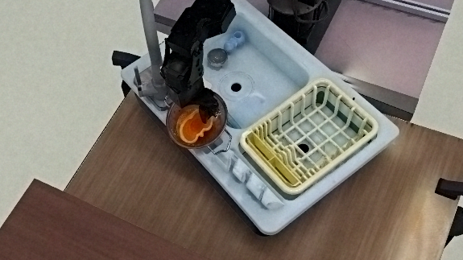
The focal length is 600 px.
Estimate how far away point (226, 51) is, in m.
1.085
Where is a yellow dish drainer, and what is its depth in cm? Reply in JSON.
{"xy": [271, 167], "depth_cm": 89.9}
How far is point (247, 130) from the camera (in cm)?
93.5
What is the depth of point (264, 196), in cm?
86.3
